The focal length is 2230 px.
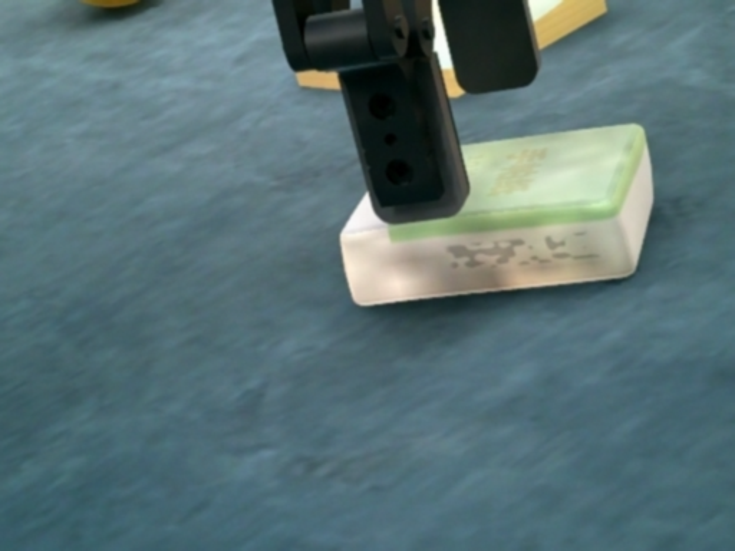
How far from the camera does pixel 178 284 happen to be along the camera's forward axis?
605 mm

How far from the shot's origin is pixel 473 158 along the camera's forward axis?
0.573 m

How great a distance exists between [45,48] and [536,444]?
1.507ft

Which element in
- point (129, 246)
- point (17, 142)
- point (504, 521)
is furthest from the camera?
point (17, 142)

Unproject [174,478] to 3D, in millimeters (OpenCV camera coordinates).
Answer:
(-43, 45, 496)

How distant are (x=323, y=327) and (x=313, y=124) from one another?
164mm

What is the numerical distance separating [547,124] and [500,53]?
0.073 m

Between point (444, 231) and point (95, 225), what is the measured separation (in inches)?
6.34

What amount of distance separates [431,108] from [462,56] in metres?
0.089

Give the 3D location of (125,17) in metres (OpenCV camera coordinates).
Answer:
(-0.097, -0.103, 0.891)

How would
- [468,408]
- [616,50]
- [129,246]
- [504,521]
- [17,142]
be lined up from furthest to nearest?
1. [17,142]
2. [616,50]
3. [129,246]
4. [468,408]
5. [504,521]

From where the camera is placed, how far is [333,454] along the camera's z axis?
1.599 ft

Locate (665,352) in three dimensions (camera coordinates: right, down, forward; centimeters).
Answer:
(6.6, 1.7, 49.3)

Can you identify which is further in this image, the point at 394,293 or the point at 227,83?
the point at 227,83

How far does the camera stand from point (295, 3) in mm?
471

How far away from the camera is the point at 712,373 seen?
18.80 inches

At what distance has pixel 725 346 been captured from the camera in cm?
48.8

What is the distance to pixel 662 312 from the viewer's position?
20.16 inches

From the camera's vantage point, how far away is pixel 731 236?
0.542 metres

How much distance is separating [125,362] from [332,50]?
0.128 m

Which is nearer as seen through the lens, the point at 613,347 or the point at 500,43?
the point at 613,347

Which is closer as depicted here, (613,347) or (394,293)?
(613,347)

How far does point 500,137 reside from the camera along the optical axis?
0.650 meters
